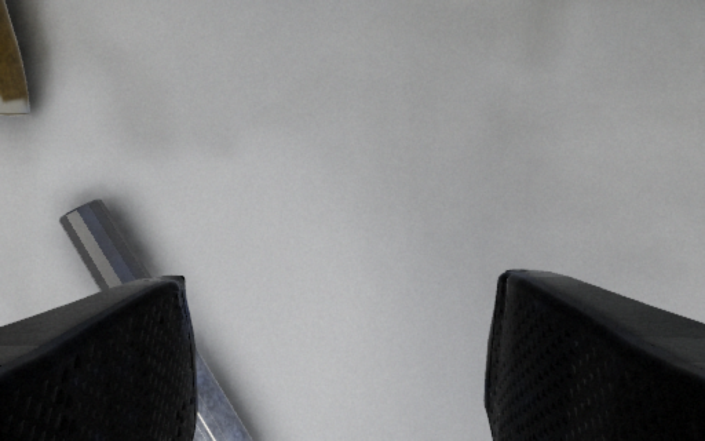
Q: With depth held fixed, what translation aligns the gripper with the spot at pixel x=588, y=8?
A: Adjust 0.070 metres right and 0.055 metres up.
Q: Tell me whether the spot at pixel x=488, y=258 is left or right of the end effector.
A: I'm going with right.
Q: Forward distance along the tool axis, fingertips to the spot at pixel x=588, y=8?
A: Something like 0.103 metres.
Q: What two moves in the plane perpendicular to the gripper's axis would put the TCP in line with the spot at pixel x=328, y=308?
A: Go 0.006 metres left and 0.032 metres down.
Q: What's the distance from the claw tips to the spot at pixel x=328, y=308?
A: approx 0.094 metres
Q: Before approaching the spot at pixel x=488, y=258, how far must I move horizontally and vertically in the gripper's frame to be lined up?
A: Move the gripper 0.043 metres right and 0.018 metres down.
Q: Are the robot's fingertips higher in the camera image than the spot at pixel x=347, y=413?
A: Yes.
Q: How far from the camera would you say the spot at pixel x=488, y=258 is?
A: Somewhere near 0.178 metres.
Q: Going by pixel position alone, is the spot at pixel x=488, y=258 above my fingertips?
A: Yes.
